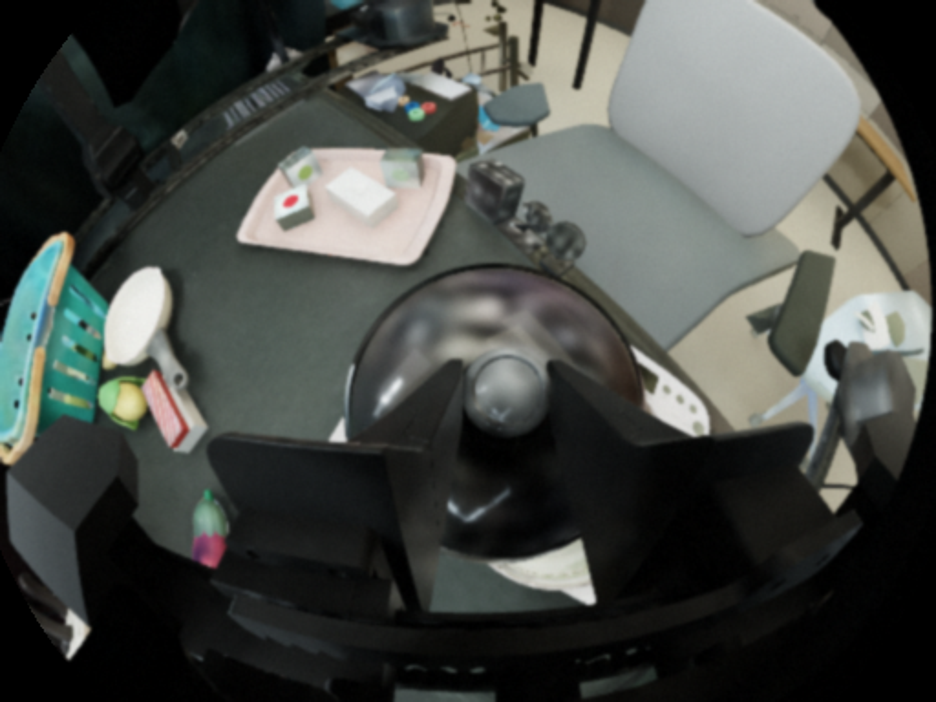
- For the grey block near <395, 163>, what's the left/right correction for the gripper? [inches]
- left by 3.2 inches
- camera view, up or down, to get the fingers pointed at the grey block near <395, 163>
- up
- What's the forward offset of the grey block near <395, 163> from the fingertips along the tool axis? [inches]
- approx. 9.9 inches
